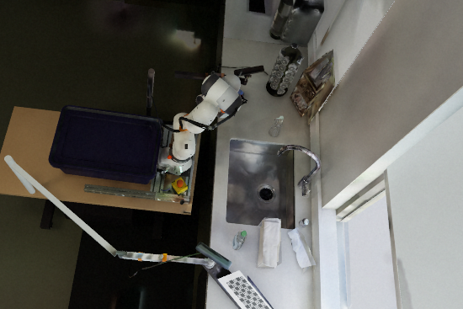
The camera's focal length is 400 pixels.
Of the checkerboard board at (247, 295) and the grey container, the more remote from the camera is the grey container.
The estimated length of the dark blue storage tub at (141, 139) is 0.61 m.
